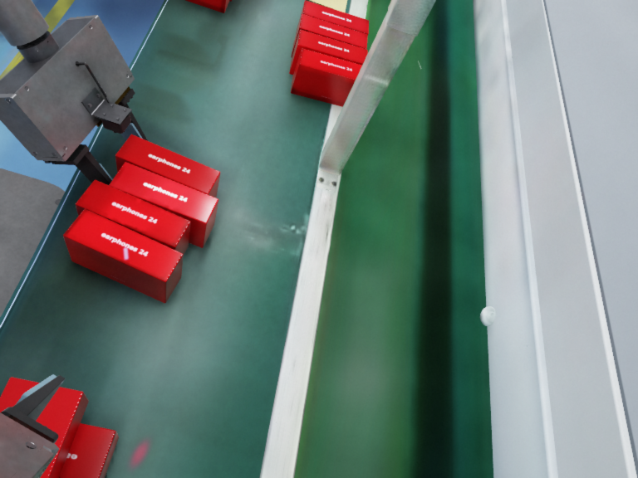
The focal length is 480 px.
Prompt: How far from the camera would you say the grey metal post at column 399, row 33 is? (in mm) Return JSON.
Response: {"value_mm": 539}

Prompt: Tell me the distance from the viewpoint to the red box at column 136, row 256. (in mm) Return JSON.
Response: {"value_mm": 529}

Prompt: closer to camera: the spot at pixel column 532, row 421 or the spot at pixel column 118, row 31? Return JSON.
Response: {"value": "spot at pixel column 532, row 421"}

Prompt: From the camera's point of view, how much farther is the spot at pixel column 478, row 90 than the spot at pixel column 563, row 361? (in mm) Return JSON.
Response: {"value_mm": 187}

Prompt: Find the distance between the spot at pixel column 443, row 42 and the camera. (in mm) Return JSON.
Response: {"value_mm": 1034}

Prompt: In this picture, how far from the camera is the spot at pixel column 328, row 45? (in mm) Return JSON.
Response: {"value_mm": 805}

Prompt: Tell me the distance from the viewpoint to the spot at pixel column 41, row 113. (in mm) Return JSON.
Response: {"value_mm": 482}

